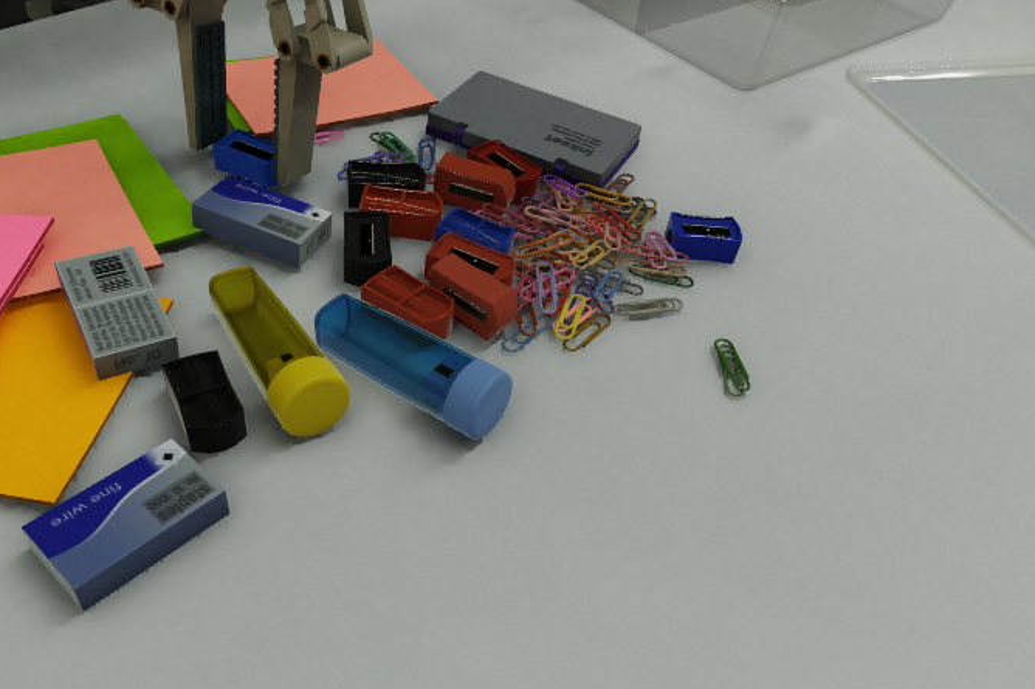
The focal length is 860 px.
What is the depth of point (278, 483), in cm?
28.6
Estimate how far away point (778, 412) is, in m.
0.33
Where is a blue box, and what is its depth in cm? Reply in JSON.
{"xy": [115, 531], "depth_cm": 25.3}
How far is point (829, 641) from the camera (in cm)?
26.5
